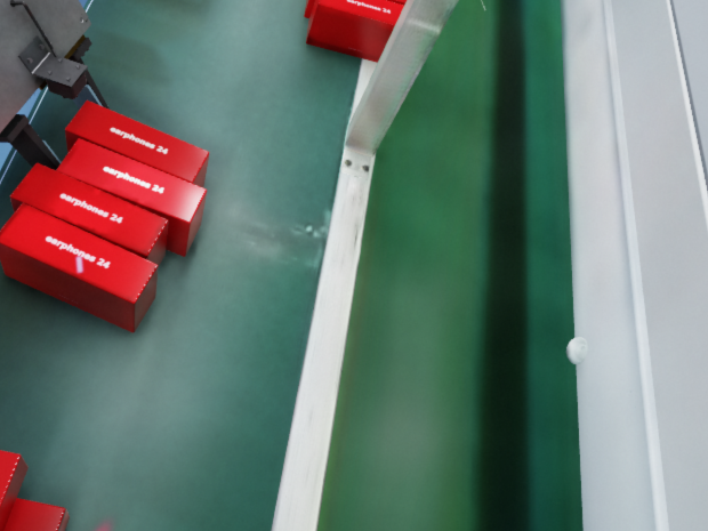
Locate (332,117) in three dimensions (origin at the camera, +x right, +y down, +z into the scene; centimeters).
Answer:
(-2.5, -17.4, 76.3)

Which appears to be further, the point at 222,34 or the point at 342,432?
the point at 222,34

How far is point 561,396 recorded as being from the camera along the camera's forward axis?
2.243 ft

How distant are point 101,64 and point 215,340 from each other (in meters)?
0.340

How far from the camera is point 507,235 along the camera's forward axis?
765 mm

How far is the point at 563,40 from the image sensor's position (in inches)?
16.56

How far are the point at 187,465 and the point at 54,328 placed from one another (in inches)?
6.45

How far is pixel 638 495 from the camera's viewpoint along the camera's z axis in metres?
0.244

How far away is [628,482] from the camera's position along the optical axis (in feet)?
0.824

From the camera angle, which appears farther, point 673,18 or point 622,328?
point 673,18

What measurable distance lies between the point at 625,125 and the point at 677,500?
0.182 m

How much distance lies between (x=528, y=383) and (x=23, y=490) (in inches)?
18.43

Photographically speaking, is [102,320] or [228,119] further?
[228,119]

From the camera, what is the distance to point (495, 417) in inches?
25.61

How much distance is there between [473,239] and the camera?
74.8cm

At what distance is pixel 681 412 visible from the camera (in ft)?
0.786

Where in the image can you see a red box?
(94, 268)

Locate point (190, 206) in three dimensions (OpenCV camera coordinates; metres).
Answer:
(-0.145, -0.053, 0.578)
